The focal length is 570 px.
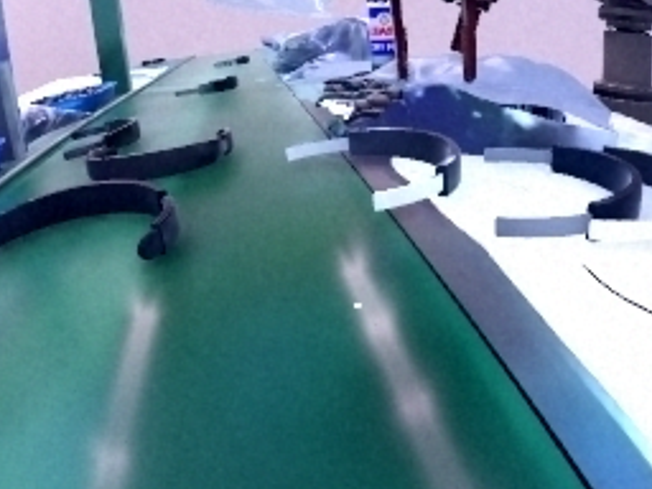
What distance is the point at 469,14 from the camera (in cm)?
40.9

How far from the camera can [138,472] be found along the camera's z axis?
0.591 feet

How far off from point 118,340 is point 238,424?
0.10 m

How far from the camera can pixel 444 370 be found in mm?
223

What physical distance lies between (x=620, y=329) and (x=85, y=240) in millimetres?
368

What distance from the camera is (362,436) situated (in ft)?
0.63

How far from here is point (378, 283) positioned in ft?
0.98

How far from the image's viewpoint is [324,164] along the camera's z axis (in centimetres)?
54.4

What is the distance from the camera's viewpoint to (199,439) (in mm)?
195

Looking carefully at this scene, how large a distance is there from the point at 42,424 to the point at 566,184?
1.308ft

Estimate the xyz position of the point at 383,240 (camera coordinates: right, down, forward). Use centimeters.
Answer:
(3.6, -0.3, 35.5)

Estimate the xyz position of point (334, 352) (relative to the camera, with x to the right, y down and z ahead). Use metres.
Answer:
(0.004, 0.047, 0.242)

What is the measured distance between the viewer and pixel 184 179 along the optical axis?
0.54m

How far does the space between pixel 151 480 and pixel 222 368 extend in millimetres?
69

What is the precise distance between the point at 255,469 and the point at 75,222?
0.35 m

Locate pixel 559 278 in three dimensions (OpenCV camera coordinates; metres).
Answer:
(0.121, 0.016, 0.276)

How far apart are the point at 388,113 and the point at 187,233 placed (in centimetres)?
27.6

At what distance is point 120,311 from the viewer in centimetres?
29.5
